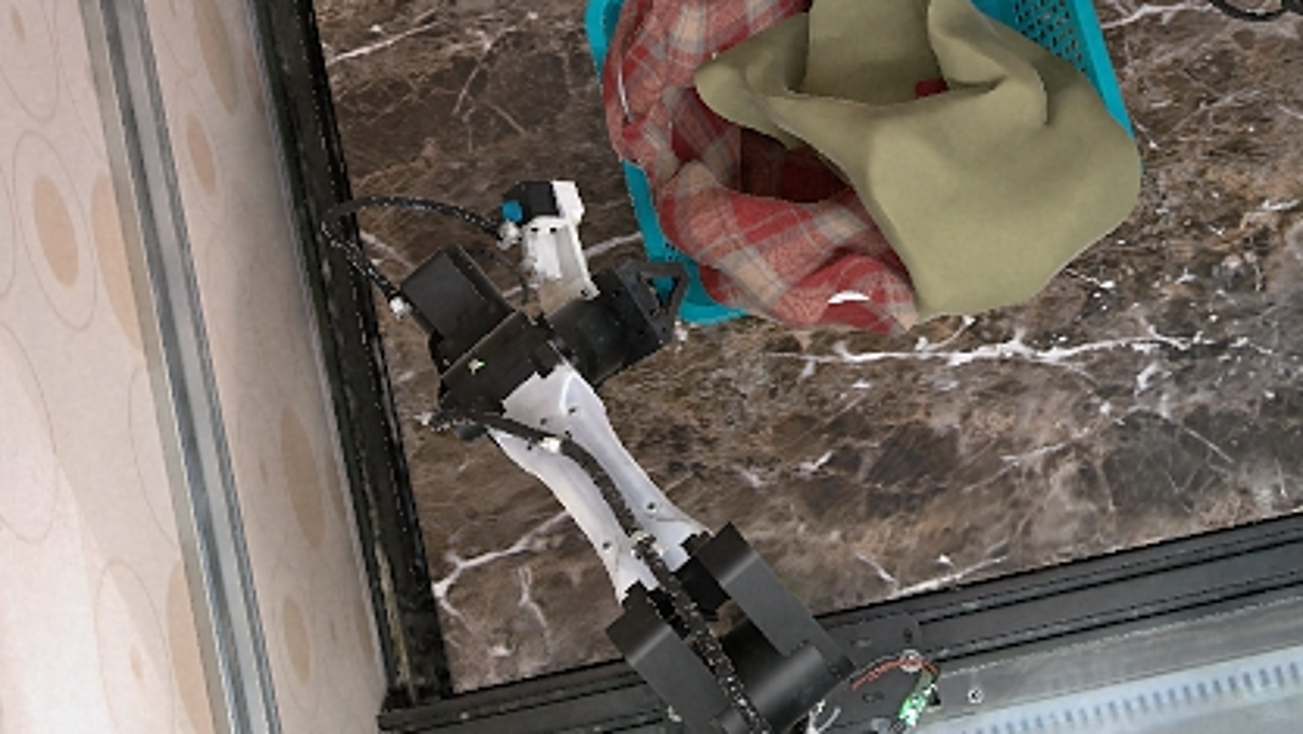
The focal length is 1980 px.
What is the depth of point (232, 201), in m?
1.422
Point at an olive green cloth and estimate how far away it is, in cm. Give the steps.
Position in the image: (985, 173)
Opposite edges: (812, 1), (1061, 265)
Apparent span = sqrt((1061 - 812)^2 + (265 - 1)^2) = 363 px
True span ≈ 27.3 cm
Depth = focal length * true span / apparent span = 1980 * 27.3 / 363 = 148.9 cm
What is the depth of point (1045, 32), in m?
1.520
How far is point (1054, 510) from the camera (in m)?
1.470
